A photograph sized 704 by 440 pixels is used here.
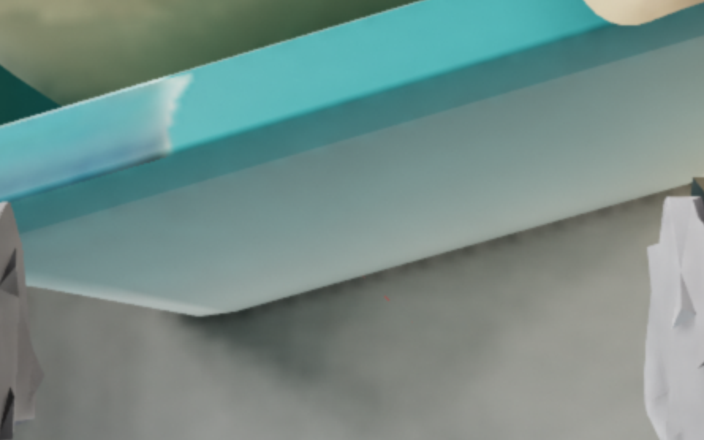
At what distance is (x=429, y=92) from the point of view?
0.921 ft

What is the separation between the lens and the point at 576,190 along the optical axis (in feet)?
1.85

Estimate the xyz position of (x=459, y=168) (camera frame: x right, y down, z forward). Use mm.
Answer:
(42, -20, 447)

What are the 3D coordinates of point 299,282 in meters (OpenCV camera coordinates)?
(-0.028, 0.034, 0.618)

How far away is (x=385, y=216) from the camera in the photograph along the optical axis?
502 millimetres

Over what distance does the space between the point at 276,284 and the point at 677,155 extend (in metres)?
0.21

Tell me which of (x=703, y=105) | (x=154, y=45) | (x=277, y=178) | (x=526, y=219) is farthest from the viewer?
(x=526, y=219)

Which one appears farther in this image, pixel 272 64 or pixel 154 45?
pixel 154 45

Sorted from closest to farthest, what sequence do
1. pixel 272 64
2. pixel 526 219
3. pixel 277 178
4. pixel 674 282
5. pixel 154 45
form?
pixel 674 282 → pixel 272 64 → pixel 154 45 → pixel 277 178 → pixel 526 219

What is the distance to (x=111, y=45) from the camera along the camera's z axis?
1.152 ft

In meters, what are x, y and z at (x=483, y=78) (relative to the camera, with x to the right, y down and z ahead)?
(0.033, -0.035, 0.281)

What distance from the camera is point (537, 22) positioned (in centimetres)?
27.1

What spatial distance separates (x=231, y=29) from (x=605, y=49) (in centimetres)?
12.0

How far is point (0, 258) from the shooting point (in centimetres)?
6.5

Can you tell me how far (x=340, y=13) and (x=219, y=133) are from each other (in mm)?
95

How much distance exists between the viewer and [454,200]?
0.51 meters

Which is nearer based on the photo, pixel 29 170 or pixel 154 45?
pixel 29 170

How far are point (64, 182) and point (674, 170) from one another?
1.259ft

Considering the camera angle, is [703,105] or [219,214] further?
[703,105]

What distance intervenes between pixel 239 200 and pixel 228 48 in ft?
0.21

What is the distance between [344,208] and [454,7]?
196 mm

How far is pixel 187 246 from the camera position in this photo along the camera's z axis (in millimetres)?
456

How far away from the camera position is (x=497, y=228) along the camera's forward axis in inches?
24.25
